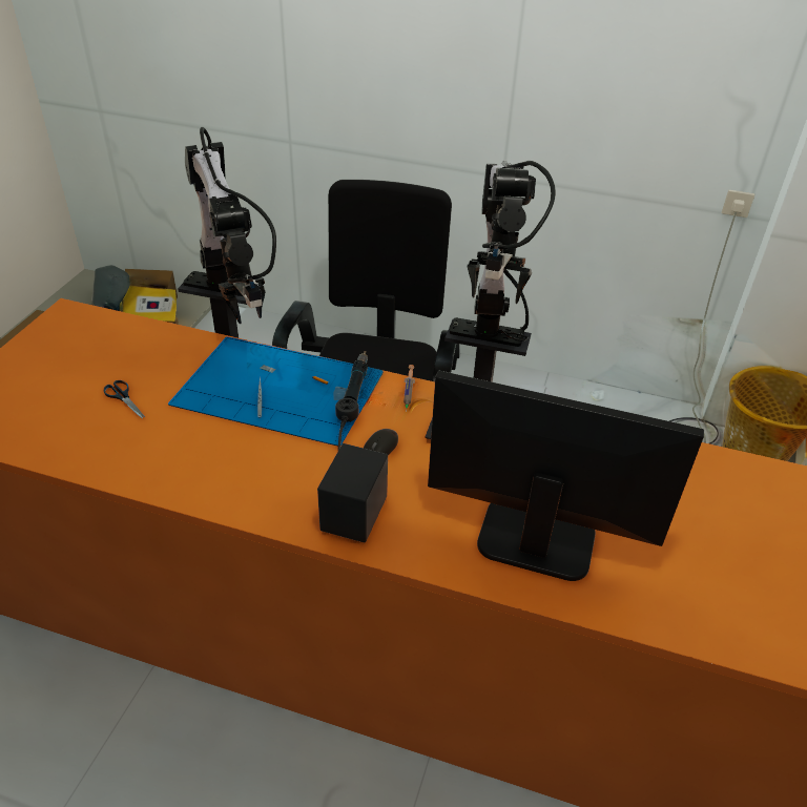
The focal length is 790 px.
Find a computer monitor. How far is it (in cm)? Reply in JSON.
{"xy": [583, 477], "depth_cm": 143.6}
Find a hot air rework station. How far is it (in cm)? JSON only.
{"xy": [348, 496], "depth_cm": 153.3}
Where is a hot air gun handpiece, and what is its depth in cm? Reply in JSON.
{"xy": [350, 414], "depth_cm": 187.1}
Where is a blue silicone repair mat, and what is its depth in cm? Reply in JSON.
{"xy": [311, 417], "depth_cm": 189.8}
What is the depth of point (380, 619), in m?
1.680
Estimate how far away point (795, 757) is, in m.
1.528
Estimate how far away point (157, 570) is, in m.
1.844
